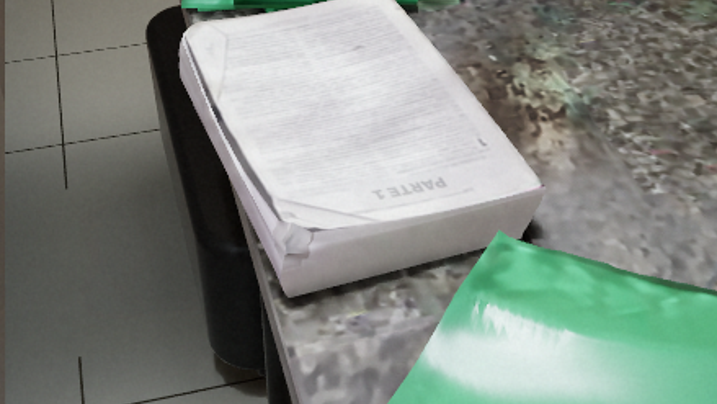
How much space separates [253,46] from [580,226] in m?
0.214

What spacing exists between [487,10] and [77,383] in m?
0.921

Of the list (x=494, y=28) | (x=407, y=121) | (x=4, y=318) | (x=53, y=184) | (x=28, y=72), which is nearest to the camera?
(x=407, y=121)

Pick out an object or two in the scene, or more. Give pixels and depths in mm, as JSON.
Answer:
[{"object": "thick white book", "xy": [402, 130], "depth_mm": 488}]

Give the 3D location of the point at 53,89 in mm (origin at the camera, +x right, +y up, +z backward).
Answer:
(-627, 232, -1867)

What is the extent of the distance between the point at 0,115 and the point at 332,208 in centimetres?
148.2

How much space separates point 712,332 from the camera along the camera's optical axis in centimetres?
38.2

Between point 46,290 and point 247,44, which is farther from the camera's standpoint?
point 46,290

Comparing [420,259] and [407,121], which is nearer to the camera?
[420,259]

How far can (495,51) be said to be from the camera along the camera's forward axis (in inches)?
24.09

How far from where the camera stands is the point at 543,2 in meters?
0.661

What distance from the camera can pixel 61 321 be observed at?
4.605 ft

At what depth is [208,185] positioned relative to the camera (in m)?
1.180

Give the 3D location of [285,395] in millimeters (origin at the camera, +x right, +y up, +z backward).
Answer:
(-95, -250, -1186)

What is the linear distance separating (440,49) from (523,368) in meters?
0.290

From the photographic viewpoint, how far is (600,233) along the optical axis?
1.587ft

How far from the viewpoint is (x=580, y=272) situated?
1.359 feet

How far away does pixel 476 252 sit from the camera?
1.544 ft
